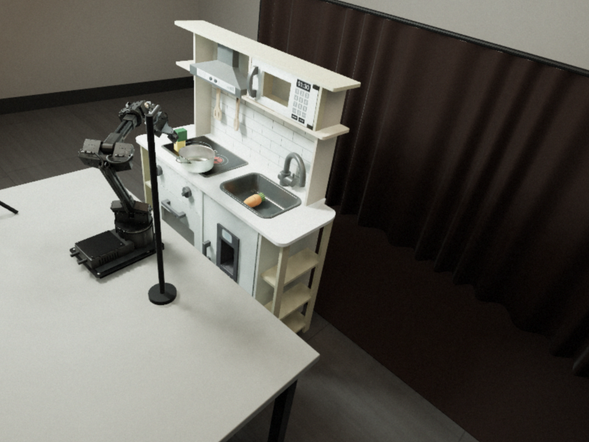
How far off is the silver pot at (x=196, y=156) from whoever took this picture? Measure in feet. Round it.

5

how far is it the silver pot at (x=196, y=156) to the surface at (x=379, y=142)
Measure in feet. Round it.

3

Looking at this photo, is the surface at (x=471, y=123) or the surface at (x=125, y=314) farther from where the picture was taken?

surface at (x=471, y=123)

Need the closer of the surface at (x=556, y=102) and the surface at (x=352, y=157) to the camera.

surface at (x=556, y=102)

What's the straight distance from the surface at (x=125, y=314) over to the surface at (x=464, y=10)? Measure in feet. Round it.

7

